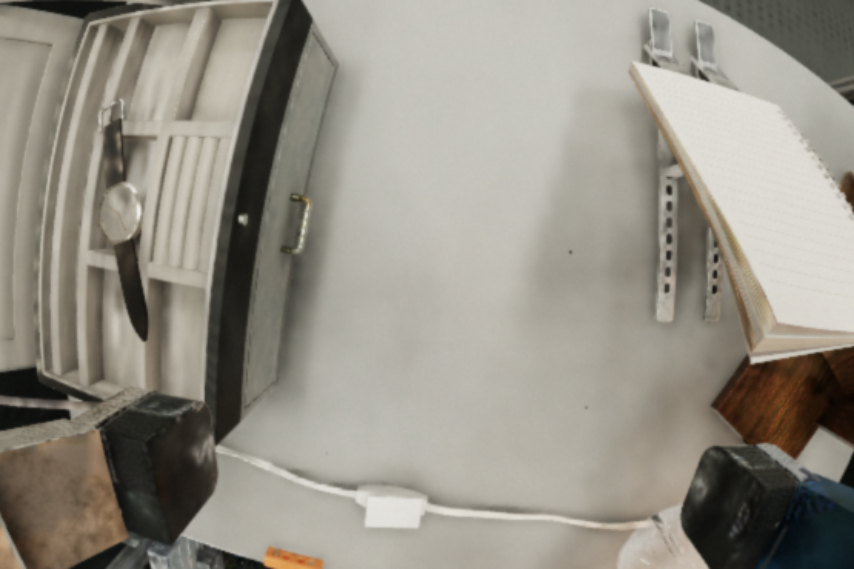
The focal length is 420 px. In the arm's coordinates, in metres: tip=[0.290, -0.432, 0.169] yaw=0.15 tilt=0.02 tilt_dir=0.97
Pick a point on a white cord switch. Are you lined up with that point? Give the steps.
White cord switch: at (390, 512)
Where the gripper would land: (443, 289)
Offset right in the image ≈ -0.025 m
Offset up in the image ≈ -0.174 m
Image right, in the arm's axes = (cos(yaw), sin(yaw)) = (cos(0.15), sin(0.15)) = (0.989, 0.149)
Image up, in the arm's axes = (-sin(yaw), cos(yaw)) = (-0.149, 0.989)
Move = offset right × image right + offset up × image up = -0.025 × (0.989, 0.149) + (-0.174) × (-0.149, 0.989) = (0.001, -0.176) m
Goal = tip + move = (0.290, -0.432) + (0.001, -0.176) = (0.291, -0.608) m
Length of the move = √(0.001² + (-0.176)²) = 0.176 m
Lined up (within 0.02 m)? 0.176 ≥ 0.02, so no
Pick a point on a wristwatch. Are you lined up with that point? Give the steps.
Wristwatch: at (123, 222)
Where the gripper would land: (443, 289)
Offset right in the image ≈ -0.178 m
Offset up in the image ≈ 0.038 m
Image right, in the arm's axes = (cos(yaw), sin(yaw)) = (cos(0.15), sin(0.15)) = (0.989, 0.149)
Image up, in the arm's axes = (-sin(yaw), cos(yaw)) = (-0.149, 0.989)
Move = offset right × image right + offset up × image up = -0.178 × (0.989, 0.149) + 0.038 × (-0.149, 0.989) = (-0.182, 0.011) m
Goal = tip + move = (0.290, -0.432) + (-0.182, 0.011) = (0.108, -0.421) m
Length of the move = √((-0.182)² + 0.011²) = 0.182 m
Lined up (within 0.02 m)? 0.182 ≥ 0.02, so no
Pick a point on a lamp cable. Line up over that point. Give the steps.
Lamp cable: at (467, 512)
Where the gripper would land: (443, 289)
Offset right in the image ≈ 0.037 m
Offset up in the image ≈ -0.178 m
Image right, in the arm's axes = (cos(yaw), sin(yaw)) = (cos(0.15), sin(0.15)) = (0.989, 0.149)
Image up, in the arm's axes = (-sin(yaw), cos(yaw)) = (-0.149, 0.989)
Move = offset right × image right + offset up × image up = 0.037 × (0.989, 0.149) + (-0.178) × (-0.149, 0.989) = (0.063, -0.171) m
Goal = tip + move = (0.290, -0.432) + (0.063, -0.171) = (0.353, -0.603) m
Length of the move = √(0.063² + (-0.171)²) = 0.182 m
Lined up before moving (within 0.02 m)? 0.182 ≥ 0.02, so no
